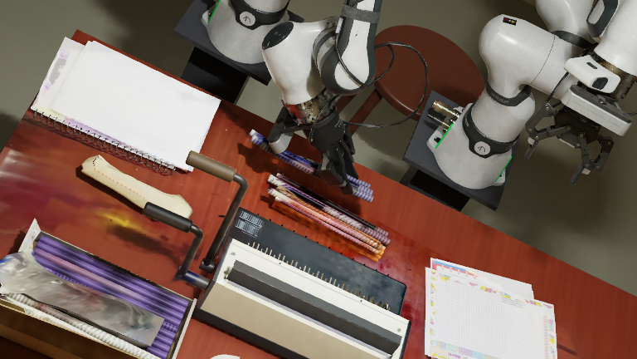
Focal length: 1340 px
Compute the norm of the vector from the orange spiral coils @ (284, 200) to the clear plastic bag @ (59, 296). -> approx 0.5 m
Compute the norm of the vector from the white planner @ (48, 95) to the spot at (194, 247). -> approx 0.5 m
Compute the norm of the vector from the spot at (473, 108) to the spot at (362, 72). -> approx 0.5 m
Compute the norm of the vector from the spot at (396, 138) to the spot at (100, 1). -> approx 0.9 m
